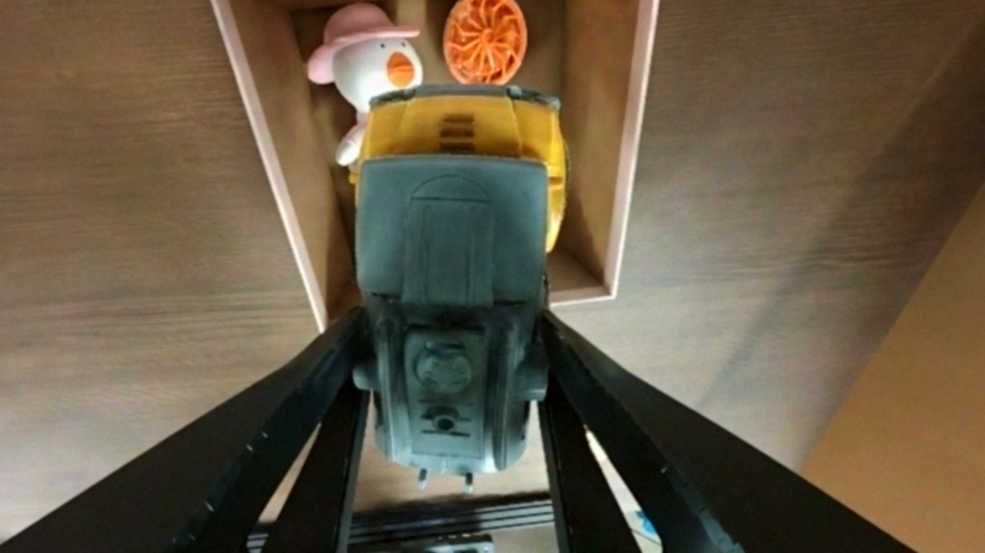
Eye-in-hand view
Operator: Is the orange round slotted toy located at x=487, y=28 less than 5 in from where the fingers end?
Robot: Nope.
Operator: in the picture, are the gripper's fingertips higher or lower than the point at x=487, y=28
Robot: Lower.
